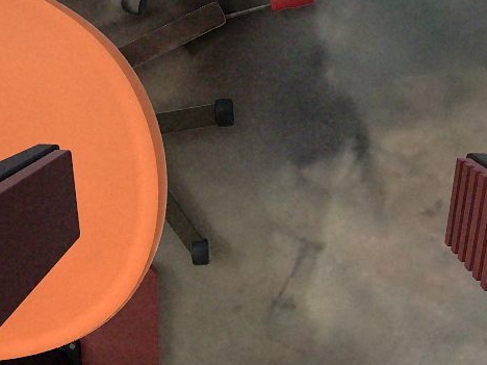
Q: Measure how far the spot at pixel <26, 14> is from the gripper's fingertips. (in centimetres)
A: 31.4 centimetres from the fingertips.
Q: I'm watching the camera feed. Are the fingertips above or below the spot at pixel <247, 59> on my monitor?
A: In the camera image, the fingertips are below the spot at pixel <247, 59>.
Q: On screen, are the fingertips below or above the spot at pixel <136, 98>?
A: In the picture, the fingertips are below the spot at pixel <136, 98>.
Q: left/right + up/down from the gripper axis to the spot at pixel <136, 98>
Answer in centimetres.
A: To line the gripper up with the spot at pixel <136, 98> in its own frame, it should move 9.7 centimetres left and 1.4 centimetres down.
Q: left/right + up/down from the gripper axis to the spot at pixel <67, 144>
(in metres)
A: It's 0.149 metres left and 0.046 metres down in the gripper's frame.
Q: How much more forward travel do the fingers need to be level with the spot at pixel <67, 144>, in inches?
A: 9.4 inches in the pointing direction.
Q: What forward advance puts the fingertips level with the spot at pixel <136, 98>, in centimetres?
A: About 25.2 centimetres along the axis.
